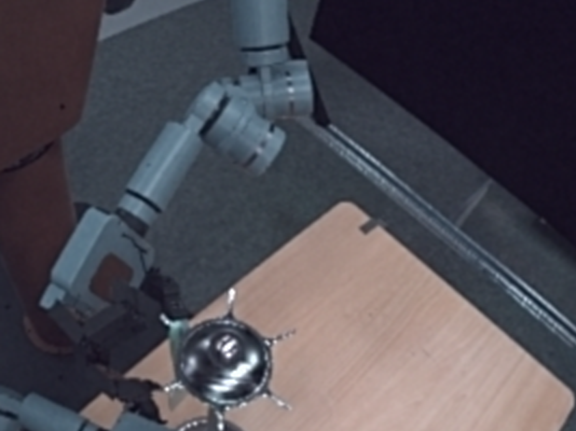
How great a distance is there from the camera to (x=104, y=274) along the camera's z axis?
554 millimetres

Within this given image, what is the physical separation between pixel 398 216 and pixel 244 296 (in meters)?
1.080

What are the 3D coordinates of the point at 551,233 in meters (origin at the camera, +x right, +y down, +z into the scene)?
(0.997, 0.062, 2.019)

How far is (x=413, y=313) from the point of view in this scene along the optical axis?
99.4 centimetres

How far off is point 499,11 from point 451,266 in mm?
887

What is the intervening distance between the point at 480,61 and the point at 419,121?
0.405 meters

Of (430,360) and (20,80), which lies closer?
(20,80)

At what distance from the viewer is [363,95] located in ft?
7.529

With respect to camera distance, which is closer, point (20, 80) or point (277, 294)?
point (20, 80)

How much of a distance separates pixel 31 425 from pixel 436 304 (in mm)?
713

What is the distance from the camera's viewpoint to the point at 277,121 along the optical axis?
2.112 meters

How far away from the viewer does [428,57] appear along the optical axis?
2.078 meters

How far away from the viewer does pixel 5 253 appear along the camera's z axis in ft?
2.906

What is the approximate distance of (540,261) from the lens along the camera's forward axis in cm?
192.4

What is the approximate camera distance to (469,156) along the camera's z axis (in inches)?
85.22

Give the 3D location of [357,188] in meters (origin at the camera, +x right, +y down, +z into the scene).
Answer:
(0.238, -0.094, 1.978)

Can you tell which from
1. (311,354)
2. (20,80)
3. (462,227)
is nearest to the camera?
(20,80)

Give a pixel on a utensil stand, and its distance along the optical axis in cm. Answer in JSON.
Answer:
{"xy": [225, 365], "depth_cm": 45.1}
